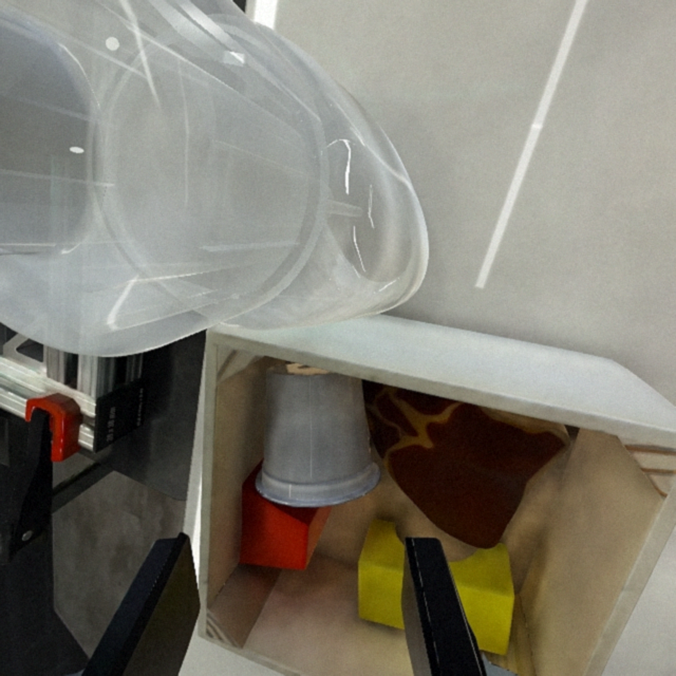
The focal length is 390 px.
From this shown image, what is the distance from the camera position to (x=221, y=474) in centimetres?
13.8

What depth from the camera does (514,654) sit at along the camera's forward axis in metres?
0.15

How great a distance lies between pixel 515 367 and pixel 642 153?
0.08 m

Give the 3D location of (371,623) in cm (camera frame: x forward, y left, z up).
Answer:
(16.9, -1.4, -12.4)

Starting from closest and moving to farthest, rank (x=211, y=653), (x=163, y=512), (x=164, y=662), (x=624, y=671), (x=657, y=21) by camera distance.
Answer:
(x=164, y=662) → (x=657, y=21) → (x=624, y=671) → (x=211, y=653) → (x=163, y=512)

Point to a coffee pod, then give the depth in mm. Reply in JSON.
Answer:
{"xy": [313, 447], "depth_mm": 136}

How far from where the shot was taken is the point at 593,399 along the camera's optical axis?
0.334ft

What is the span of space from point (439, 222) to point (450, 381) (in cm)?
7.4

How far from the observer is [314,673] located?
5.78 inches

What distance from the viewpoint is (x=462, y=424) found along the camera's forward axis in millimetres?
154

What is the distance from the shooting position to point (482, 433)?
153 millimetres

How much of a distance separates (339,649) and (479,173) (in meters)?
0.19

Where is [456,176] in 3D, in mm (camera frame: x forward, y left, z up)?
(144, -44, 60)

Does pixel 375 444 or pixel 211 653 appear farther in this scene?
pixel 211 653

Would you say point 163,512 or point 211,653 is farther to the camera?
point 163,512

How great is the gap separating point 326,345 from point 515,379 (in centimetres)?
5.5

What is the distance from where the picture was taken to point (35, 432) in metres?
0.23

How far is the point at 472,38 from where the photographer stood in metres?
0.13
